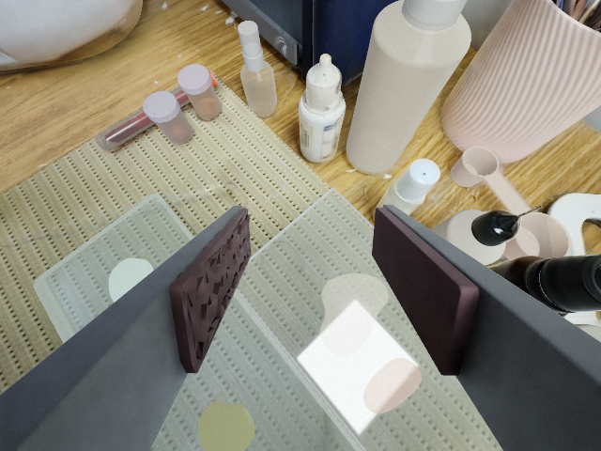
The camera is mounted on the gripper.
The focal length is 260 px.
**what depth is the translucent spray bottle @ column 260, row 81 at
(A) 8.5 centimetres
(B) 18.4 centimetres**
(B)

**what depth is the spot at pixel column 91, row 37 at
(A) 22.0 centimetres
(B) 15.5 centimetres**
(A)

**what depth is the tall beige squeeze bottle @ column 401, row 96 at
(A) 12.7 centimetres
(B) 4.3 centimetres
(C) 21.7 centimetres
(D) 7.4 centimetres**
(A)

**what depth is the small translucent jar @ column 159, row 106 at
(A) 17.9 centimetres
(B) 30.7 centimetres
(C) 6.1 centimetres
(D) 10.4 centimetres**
(A)

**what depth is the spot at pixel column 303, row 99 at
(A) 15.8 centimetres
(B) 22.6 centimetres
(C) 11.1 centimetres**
(A)

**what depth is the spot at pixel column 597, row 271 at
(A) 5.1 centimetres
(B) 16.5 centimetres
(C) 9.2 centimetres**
(C)

